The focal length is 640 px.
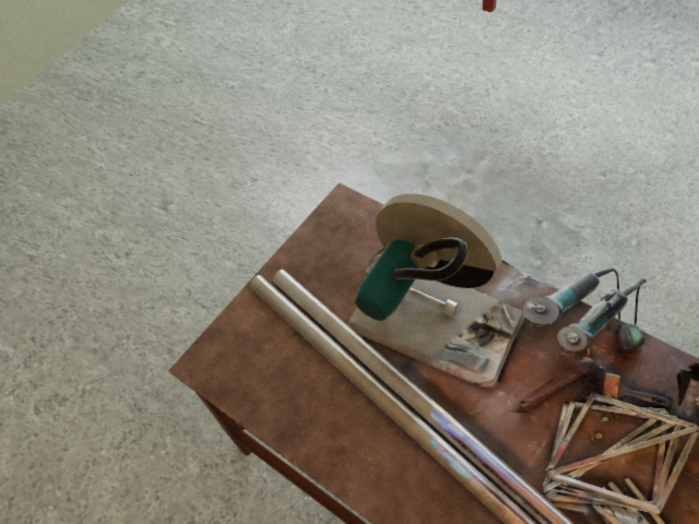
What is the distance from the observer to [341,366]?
1785 millimetres

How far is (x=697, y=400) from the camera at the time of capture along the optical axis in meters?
1.65

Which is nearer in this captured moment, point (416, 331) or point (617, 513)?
point (617, 513)

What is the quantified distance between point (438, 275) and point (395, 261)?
0.21m

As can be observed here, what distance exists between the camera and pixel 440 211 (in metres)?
1.54

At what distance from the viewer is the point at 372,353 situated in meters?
1.79

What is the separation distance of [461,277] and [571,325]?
33.2 cm

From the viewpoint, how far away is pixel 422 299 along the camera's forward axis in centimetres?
188.6

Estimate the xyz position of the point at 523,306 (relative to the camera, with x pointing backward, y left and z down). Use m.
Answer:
(-1.810, -0.495, 0.126)

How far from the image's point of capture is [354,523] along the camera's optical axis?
2089 mm

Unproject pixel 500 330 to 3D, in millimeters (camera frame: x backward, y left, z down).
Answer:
(-1799, -428, 193)

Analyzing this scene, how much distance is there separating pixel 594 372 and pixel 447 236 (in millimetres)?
547

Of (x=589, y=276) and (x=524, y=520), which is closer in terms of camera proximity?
(x=524, y=520)

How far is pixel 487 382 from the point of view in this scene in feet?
5.69

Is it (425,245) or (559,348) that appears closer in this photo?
(425,245)

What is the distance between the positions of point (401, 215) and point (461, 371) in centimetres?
47.1

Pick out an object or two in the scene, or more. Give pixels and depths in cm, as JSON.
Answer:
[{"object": "steel pipe", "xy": [319, 337], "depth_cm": 183.5}, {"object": "shiny steel pipes", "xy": [314, 309], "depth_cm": 189.9}, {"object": "tape measure", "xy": [629, 341], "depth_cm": 174.5}, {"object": "teal angle grinder", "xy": [536, 313], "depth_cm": 178.5}]

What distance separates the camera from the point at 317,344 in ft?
6.01
